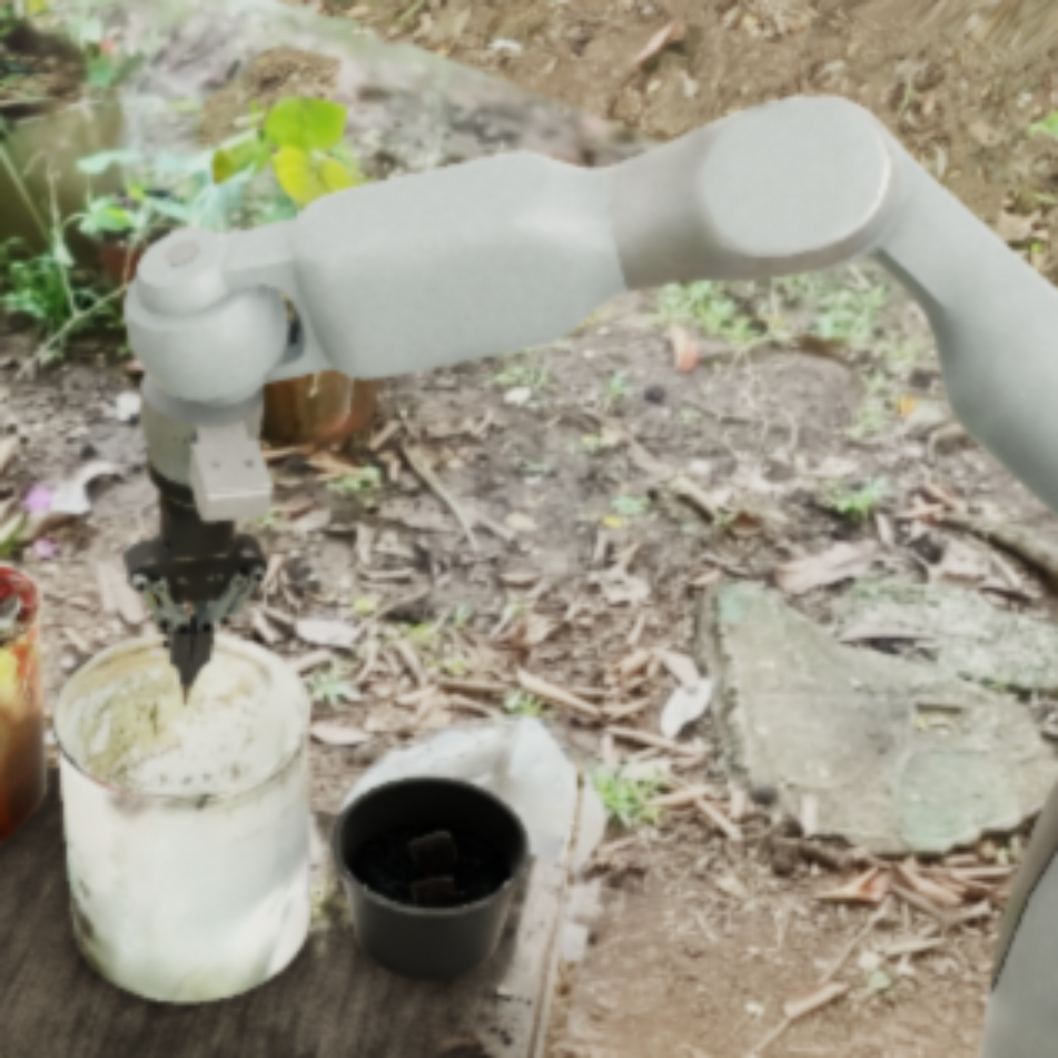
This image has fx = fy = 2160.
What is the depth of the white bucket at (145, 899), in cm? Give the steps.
True span: about 17.4 cm
Edge pixels: (63, 816), (309, 816)
Span in the image = 309 - 63 = 246 px
Depth = focal length * true span / span in the image = 2160 * 17.4 / 246 = 152.8 cm
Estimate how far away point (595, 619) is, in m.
3.059
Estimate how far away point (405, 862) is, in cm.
161.6
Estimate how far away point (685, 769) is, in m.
2.814
